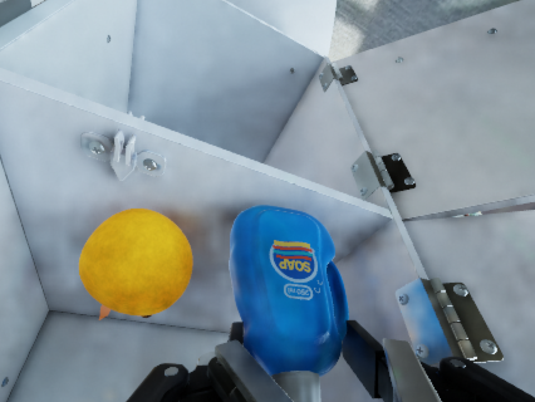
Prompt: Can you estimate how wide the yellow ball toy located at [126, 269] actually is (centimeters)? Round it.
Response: ~6 centimeters

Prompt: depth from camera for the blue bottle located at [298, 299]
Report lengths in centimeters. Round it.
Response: ~14 centimeters

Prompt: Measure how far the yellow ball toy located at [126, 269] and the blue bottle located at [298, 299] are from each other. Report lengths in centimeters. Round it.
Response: ~9 centimeters

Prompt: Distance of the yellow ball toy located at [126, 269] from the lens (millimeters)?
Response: ~146 millimeters

